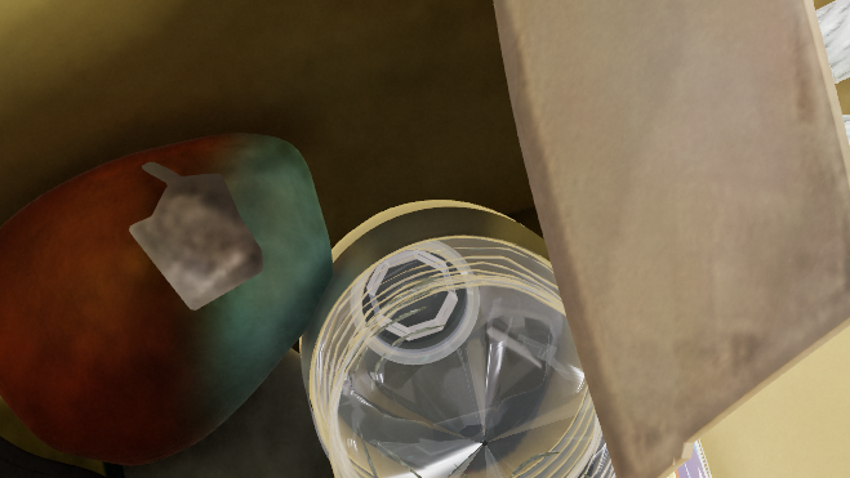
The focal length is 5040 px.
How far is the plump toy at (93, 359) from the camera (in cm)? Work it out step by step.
Real size ≈ 6.2 cm
Endpoints: (45, 192), (123, 464)
Size in pixels = √((123 − 45)² + (464 − 192)²) = 283 px
Distance = focal length × real size / size in pixels = 5040 × 6.2 / 283 = 110.4 cm
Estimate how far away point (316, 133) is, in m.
1.121
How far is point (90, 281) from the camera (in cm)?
106.9
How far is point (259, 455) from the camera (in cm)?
111.6
